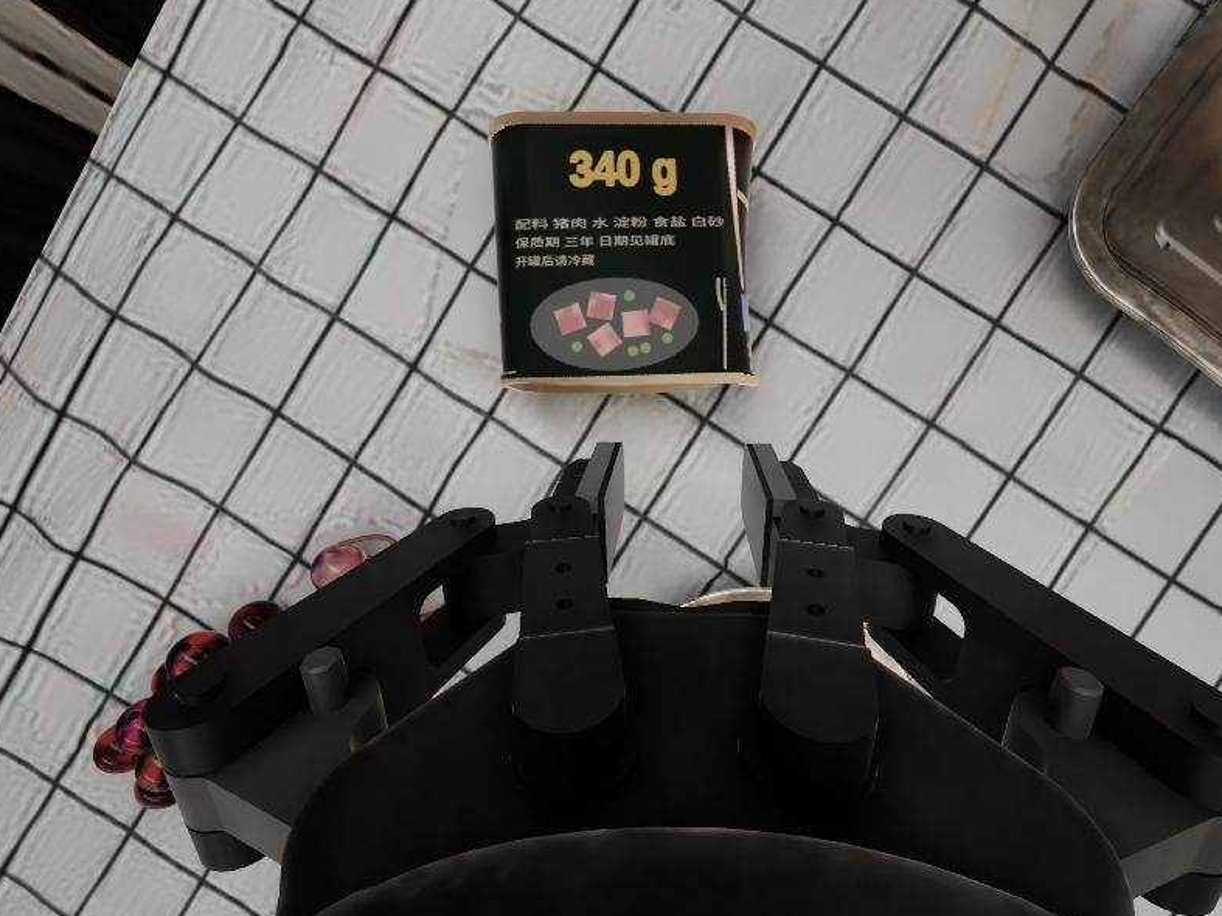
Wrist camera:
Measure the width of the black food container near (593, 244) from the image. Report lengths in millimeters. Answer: 84 millimeters
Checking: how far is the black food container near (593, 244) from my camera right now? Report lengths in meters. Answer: Roughly 0.188 meters.
